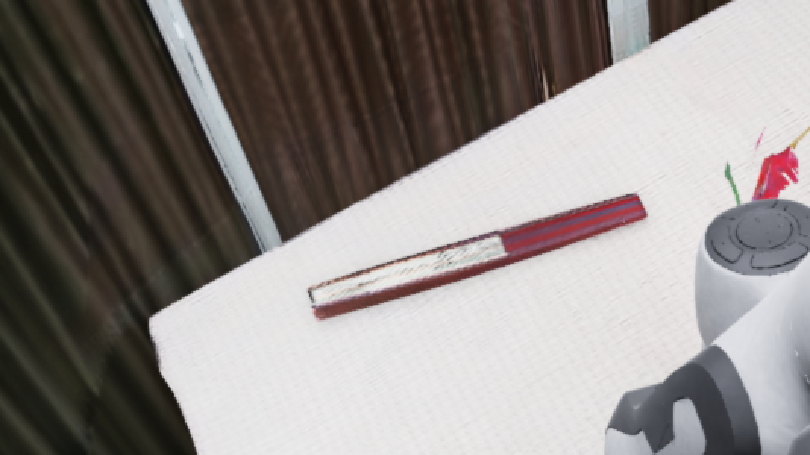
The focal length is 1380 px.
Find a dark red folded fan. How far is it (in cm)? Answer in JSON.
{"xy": [561, 229], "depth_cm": 129.1}
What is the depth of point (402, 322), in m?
1.287
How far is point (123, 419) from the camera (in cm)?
150.7
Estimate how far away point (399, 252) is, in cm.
133.3
